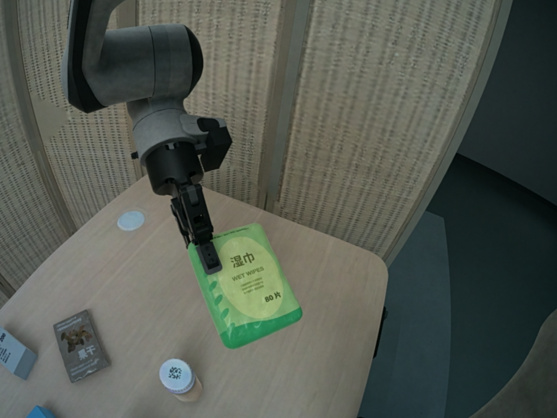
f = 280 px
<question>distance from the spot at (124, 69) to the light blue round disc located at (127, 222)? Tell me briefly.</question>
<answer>~17.0 inches</answer>
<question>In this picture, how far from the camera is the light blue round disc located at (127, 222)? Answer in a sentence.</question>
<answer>I'd estimate 23.0 inches.</answer>
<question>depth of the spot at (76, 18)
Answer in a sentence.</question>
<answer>It's 5.3 inches away.</answer>
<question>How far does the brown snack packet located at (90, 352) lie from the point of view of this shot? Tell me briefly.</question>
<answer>Estimated at 13.3 inches.</answer>
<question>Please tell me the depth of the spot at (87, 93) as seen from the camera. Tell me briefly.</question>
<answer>9.1 inches or so.</answer>
